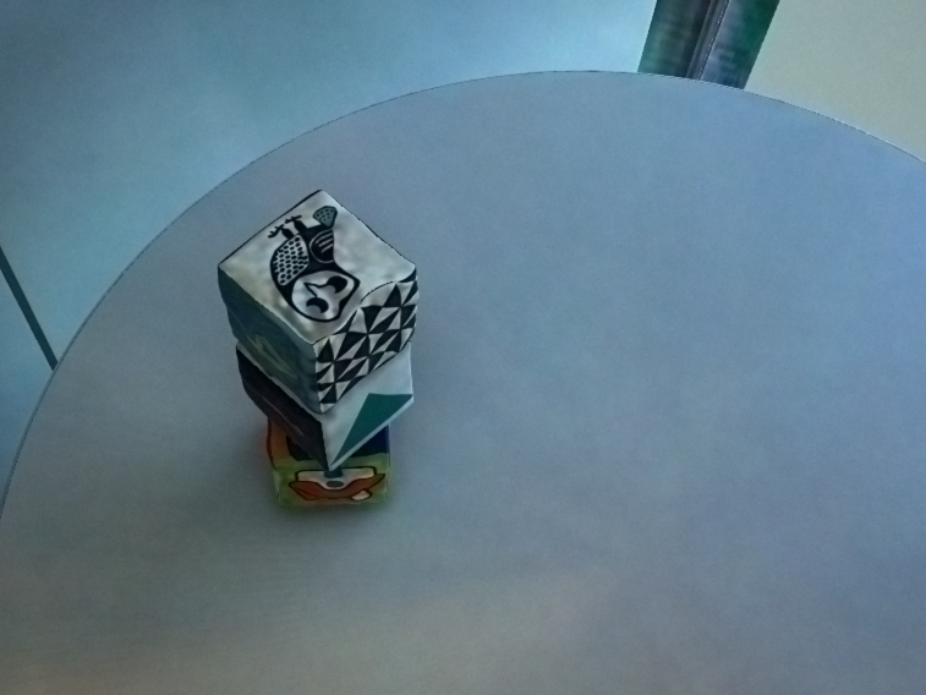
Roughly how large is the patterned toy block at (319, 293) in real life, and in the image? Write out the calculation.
Real span ~ 10.3 cm
Edges: (265, 227), (379, 367)
Span in the image = sqrt((379 - 265)**2 + (367 - 227)**2) = 181 px
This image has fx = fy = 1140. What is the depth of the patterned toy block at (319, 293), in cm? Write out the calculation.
Distance = focal length * real span / span in the image = 1140 * 10.3 / 181 = 64.9 cm
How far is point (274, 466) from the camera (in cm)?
74.4
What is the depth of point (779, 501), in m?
0.839
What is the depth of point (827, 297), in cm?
91.8
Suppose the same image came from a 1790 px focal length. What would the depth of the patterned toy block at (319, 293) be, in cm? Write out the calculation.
Distance = focal length * real span / span in the image = 1790 * 10.3 / 181 = 101.9 cm
